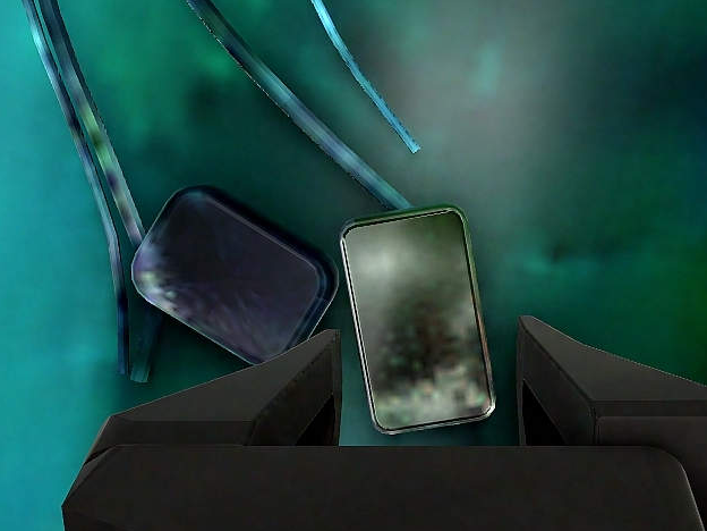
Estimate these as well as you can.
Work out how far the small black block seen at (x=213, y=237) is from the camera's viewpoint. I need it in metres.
Roughly 0.21 metres.

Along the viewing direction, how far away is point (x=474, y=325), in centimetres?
About 21 centimetres from the camera.

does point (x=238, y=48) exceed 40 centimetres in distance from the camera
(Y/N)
N

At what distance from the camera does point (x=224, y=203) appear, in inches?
8 inches or so.

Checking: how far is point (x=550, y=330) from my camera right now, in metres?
Approximately 0.18 metres.

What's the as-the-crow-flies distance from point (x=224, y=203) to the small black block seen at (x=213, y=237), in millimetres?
I'd say 7 millimetres.

